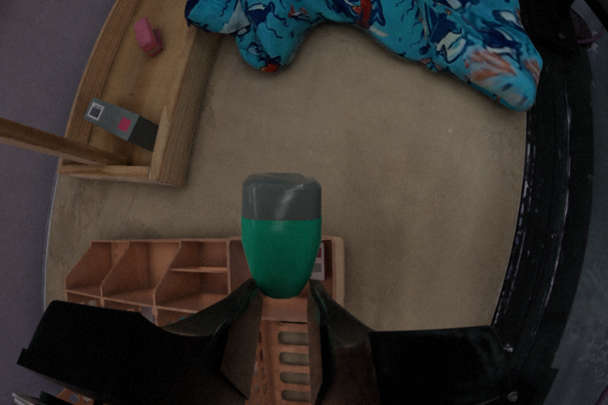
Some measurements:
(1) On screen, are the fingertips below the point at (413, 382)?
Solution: No.
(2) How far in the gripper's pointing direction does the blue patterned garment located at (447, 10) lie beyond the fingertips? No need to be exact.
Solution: About 10 in.
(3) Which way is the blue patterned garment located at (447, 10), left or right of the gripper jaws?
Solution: Right.
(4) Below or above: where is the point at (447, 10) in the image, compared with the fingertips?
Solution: Above.
